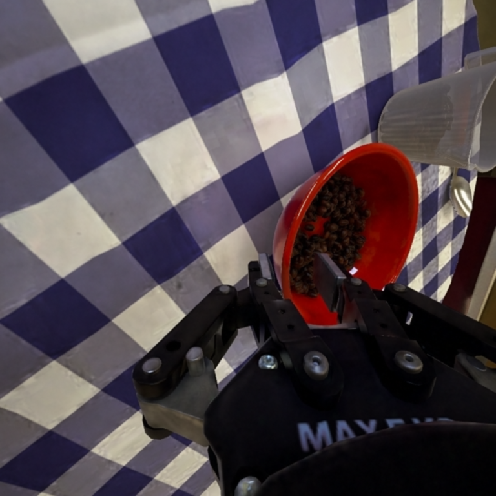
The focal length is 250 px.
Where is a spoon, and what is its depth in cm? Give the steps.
Position in the image: (462, 194)
Edges: (460, 176), (460, 216)
Apparent size = 216 - 176 = 40 px
True size ~ 5.7 cm
Depth = focal length * true size / apparent size = 250 * 5.7 / 40 = 35.6 cm
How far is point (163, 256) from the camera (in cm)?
18.3
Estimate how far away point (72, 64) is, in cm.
12.8
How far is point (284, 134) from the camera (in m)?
0.20
